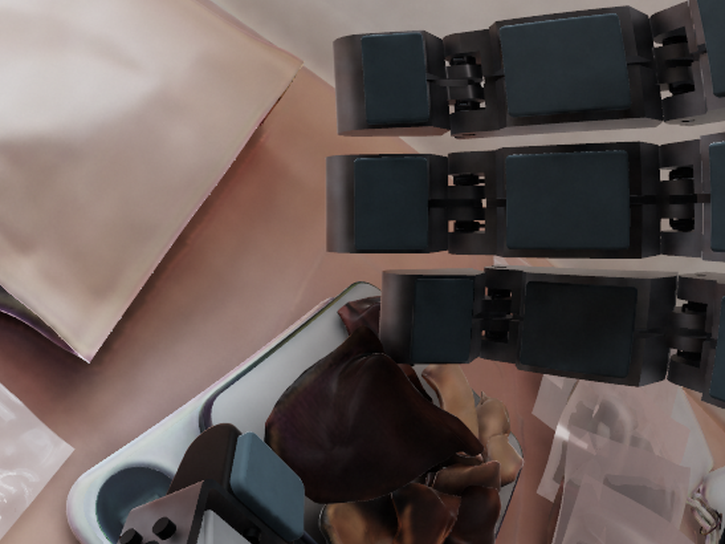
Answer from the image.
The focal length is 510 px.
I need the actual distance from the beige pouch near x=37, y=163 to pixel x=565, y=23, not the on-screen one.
6.7in
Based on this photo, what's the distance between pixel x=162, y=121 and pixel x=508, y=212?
6.0in
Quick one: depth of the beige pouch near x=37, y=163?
5.9in
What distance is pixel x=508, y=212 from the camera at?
4.7in
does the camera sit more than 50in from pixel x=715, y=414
No
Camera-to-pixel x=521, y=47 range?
4.3in
